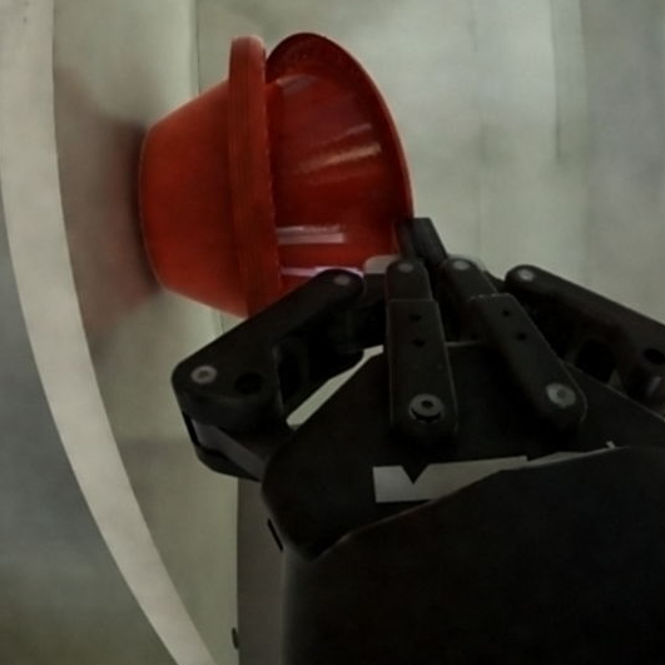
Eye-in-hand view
Q: Of the point at x=582, y=90 and the point at x=185, y=420, which sits deeper in the scene?
A: The point at x=582, y=90
Q: how far apart the point at x=201, y=560 and the point at x=582, y=90
(Unit: m)
A: Around 0.524 m
Q: Which would the camera see as farther away: the point at x=291, y=142 or the point at x=279, y=397?
A: The point at x=291, y=142
Q: whether the point at x=26, y=319 is farther from the viewer than the point at x=201, y=560
Yes or no?
A: No
Q: At what distance from the camera does the point at x=608, y=428 appear? (Unit: m)
A: Around 0.078 m
